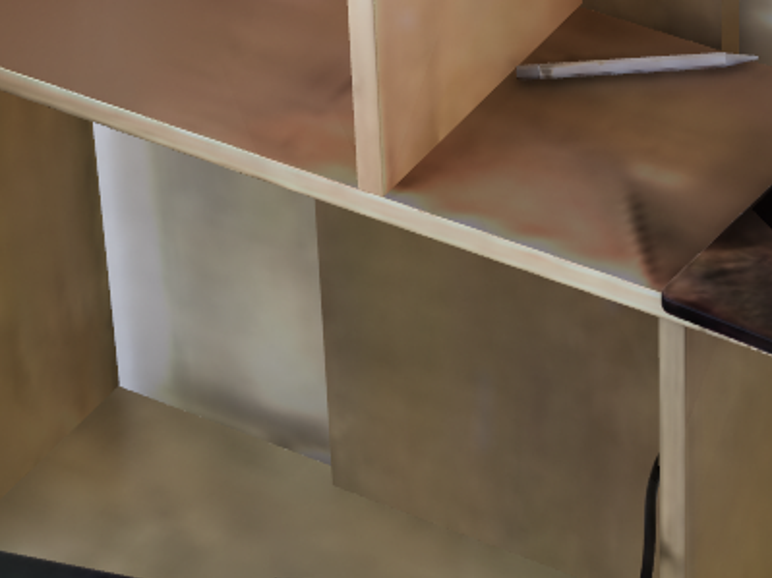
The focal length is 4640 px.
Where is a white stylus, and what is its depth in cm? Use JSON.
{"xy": [606, 64], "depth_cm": 273.6}
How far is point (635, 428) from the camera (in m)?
2.996
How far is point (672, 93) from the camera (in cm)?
272.4
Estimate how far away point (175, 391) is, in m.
3.302
